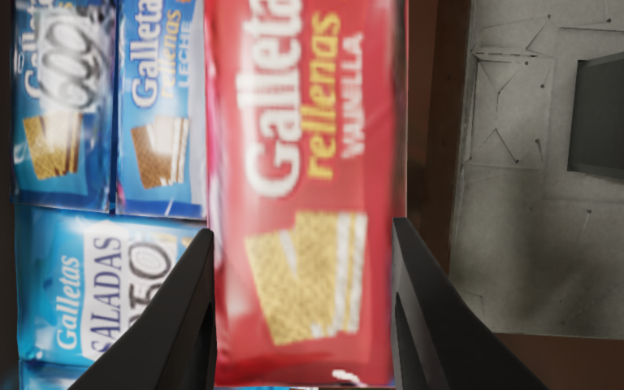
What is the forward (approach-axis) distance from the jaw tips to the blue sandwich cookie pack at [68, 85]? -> Around 12.4 cm
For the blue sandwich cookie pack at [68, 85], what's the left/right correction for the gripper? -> 9.5 cm left
